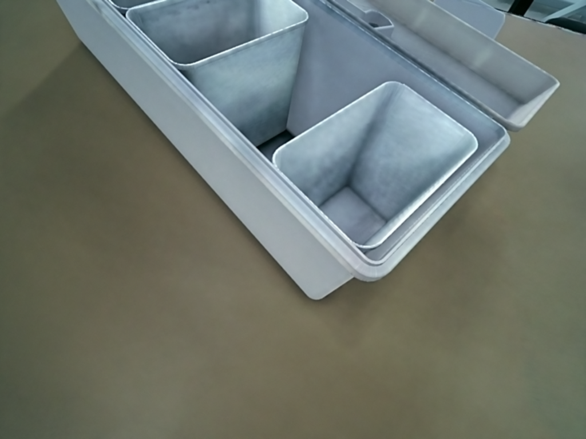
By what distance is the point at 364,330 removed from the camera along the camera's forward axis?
0.178 meters

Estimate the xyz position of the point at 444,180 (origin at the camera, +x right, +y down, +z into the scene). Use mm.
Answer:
(64, -16, 114)

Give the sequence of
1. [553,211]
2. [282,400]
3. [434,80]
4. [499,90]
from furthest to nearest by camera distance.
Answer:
[553,211] > [499,90] > [282,400] > [434,80]

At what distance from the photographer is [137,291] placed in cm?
17.1

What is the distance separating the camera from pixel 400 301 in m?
0.189

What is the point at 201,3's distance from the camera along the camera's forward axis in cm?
16.3

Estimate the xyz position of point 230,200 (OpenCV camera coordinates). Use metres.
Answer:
(-0.043, -0.013, 0.184)

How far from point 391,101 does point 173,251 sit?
167mm

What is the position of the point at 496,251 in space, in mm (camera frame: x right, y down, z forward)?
(163, 26, 217)

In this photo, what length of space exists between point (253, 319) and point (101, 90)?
24.4 cm

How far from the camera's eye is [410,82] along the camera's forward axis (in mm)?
143

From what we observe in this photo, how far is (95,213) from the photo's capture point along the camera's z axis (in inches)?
7.53

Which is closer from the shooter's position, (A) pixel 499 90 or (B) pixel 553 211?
(A) pixel 499 90

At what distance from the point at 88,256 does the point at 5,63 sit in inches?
8.68

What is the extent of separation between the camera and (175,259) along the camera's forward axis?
0.601ft

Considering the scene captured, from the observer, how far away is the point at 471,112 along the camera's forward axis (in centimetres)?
13.0

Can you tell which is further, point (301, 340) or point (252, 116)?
point (252, 116)

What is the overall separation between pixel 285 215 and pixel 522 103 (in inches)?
8.22

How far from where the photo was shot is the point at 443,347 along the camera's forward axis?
179 millimetres

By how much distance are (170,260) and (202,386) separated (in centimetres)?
7.9

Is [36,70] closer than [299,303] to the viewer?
No

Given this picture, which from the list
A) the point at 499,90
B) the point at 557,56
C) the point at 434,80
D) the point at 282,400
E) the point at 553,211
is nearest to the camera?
the point at 434,80

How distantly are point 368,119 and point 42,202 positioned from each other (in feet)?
0.748
